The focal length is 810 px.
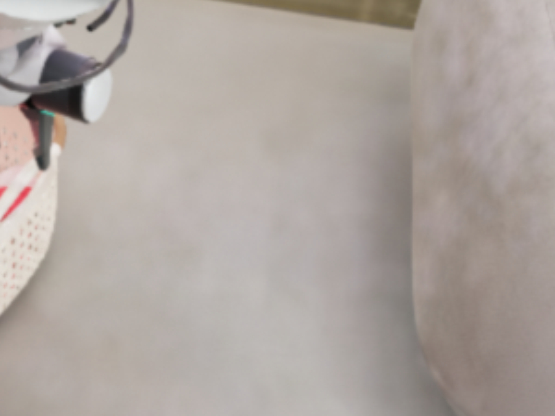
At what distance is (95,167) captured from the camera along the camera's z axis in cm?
90.4

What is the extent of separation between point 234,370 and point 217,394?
3.1 cm

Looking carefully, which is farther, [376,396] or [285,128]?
[285,128]

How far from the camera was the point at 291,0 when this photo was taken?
3.901 feet

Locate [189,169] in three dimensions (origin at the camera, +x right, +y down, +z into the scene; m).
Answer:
(-0.100, -0.044, 0.922)

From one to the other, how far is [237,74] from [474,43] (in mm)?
458

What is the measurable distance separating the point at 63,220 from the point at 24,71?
345mm

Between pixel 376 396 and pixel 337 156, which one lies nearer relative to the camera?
pixel 376 396

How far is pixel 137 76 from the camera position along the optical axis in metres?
1.036

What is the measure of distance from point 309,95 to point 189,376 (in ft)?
1.495

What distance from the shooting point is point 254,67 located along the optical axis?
3.546ft

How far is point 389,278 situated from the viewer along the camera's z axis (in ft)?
2.768

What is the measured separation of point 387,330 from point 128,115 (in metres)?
0.407

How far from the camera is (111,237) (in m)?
0.830

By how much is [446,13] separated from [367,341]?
0.994 ft

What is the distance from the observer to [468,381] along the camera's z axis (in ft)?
1.928

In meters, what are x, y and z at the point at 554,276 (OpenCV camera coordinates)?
(0.161, 0.041, 0.508)

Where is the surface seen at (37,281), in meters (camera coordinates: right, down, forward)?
(-0.234, 0.072, 0.774)

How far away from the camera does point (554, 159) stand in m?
0.510

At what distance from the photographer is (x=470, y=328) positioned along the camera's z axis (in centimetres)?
56.8
